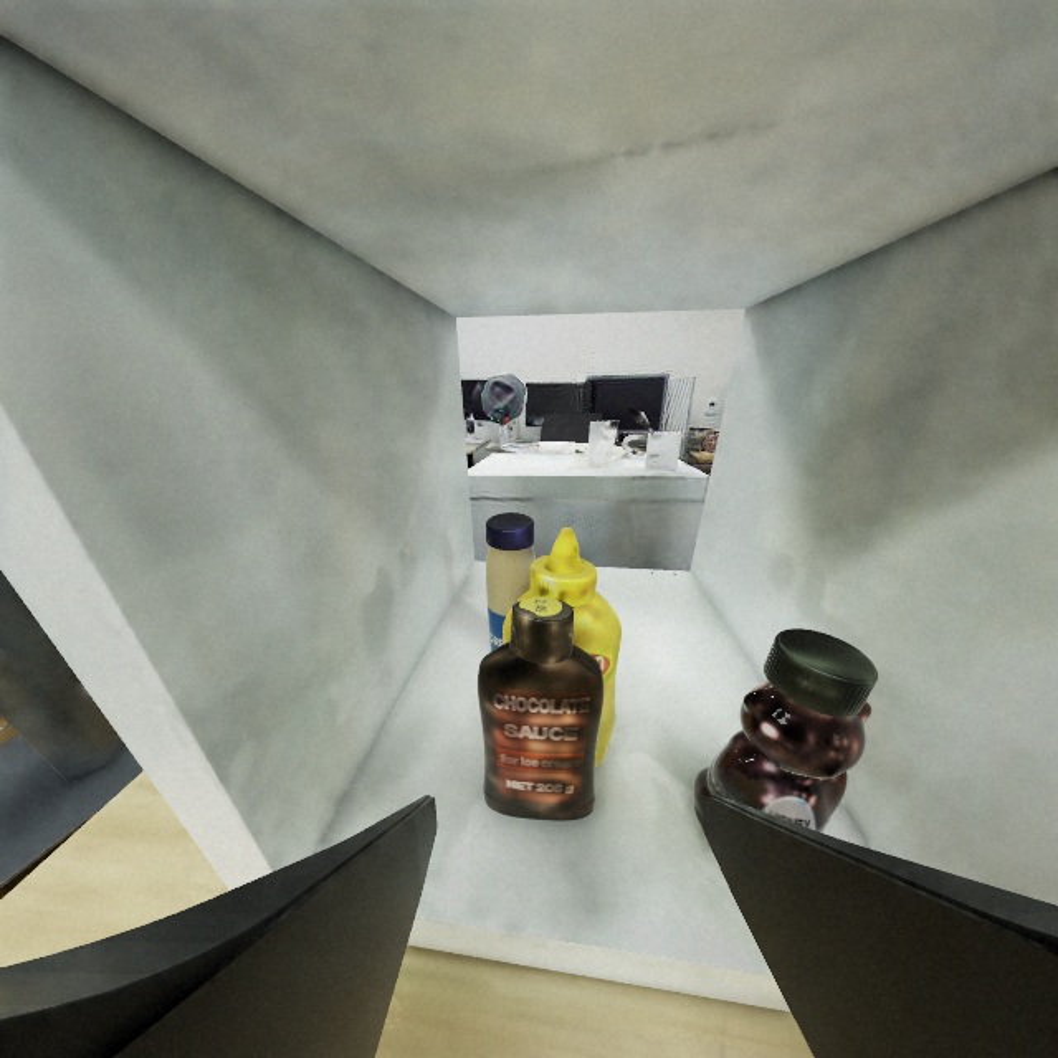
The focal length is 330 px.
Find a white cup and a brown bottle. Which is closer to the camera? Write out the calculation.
White cup: at (604, 432), depth ≈ 72.9 cm
Brown bottle: at (556, 701), depth ≈ 17.0 cm
Comparison: 17.0 < 72.9
Answer: brown bottle
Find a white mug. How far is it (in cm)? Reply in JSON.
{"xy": [660, 447], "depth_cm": 69.3}
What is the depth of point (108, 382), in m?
0.104
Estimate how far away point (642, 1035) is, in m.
0.165
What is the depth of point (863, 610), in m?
0.212
